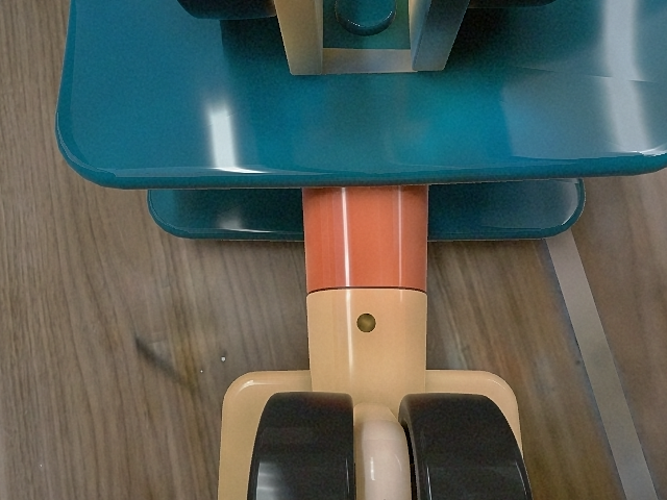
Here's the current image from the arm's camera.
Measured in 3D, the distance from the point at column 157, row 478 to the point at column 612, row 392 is 271 mm.
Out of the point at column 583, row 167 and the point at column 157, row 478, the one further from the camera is the point at column 157, row 478.
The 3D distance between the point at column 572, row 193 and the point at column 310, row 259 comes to 153 mm.
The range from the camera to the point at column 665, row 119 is 130 mm.
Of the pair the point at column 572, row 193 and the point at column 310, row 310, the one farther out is the point at column 572, row 193.
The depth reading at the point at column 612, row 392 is 211 mm.
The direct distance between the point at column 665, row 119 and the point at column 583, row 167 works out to 35 mm.
